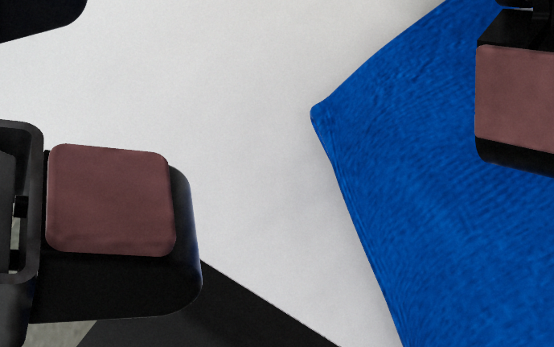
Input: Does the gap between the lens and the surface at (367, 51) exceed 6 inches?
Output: yep
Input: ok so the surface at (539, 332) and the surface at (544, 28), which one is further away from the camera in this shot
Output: the surface at (539, 332)
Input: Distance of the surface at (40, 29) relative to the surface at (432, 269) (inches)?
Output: 4.5 inches
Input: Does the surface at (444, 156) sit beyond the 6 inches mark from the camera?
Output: yep
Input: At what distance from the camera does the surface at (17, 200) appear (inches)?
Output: 5.4 inches
